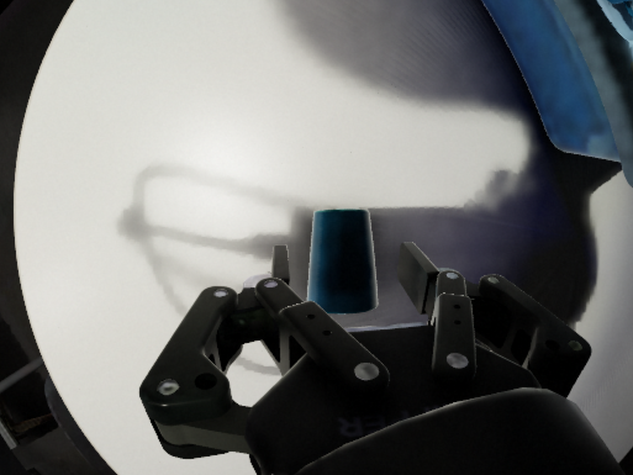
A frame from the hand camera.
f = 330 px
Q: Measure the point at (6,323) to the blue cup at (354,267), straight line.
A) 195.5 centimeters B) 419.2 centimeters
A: A)
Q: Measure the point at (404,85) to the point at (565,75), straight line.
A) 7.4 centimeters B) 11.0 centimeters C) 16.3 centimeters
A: B)
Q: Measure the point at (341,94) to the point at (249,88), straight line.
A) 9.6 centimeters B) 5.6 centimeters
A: B)
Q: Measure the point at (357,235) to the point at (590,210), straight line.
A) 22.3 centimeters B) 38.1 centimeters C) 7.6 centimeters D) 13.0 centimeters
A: A)
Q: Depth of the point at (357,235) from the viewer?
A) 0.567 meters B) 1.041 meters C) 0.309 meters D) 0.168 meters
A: D)
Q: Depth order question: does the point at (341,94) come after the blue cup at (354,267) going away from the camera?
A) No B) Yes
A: B)
